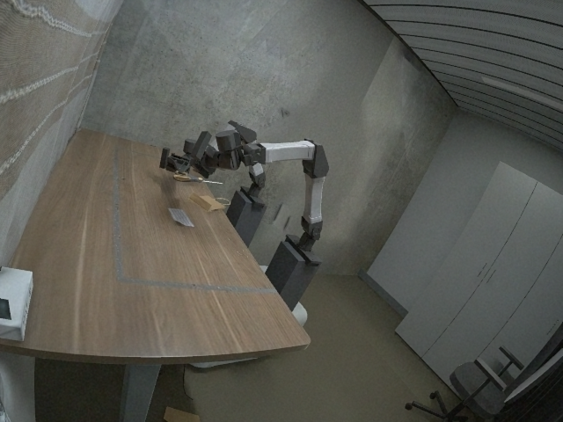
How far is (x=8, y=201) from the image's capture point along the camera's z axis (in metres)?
0.33

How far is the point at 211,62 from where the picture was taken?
1579mm

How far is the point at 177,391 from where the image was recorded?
117.9 centimetres

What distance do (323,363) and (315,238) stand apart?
3.791 feet

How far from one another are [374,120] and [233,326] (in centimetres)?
225.1

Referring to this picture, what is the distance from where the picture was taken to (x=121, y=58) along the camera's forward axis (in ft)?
4.32

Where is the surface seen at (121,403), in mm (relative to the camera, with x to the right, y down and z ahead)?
(-406, 491, 555)

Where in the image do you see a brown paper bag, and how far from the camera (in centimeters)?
(208, 205), 117.3 centimeters

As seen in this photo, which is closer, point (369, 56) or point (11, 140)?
point (11, 140)

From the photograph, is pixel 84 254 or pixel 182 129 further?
pixel 182 129

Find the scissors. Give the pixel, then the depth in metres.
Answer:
(185, 178), 1.071 metres

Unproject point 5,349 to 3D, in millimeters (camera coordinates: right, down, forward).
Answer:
(-467, 235, 298)

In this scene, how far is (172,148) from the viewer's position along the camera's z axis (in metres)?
1.74

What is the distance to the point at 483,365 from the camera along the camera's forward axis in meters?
1.23

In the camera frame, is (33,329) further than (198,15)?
No

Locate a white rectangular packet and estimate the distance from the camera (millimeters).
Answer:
(177,215), 1012 millimeters

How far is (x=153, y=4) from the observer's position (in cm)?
123.8

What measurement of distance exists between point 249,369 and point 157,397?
58.9cm

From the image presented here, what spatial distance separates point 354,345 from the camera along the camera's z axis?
7.062 ft

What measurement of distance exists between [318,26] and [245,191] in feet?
4.14
